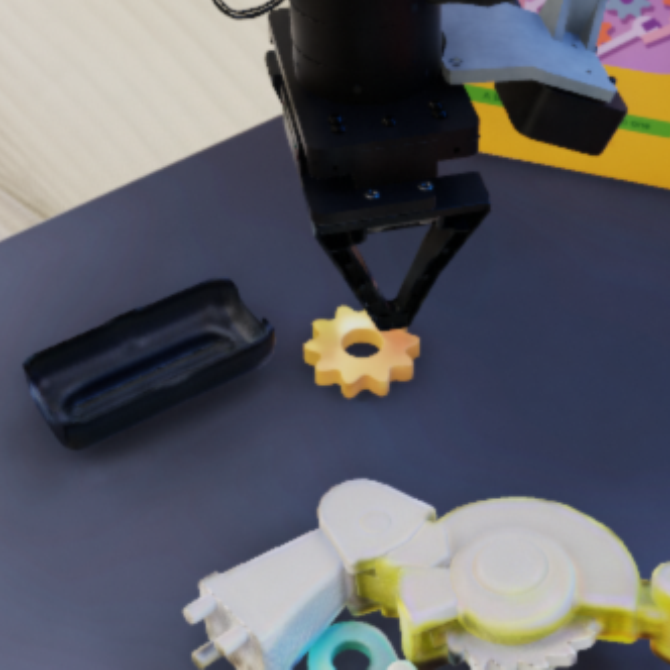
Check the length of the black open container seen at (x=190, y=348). It measures roughly 109 mm.
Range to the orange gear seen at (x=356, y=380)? Depth: 634 mm.
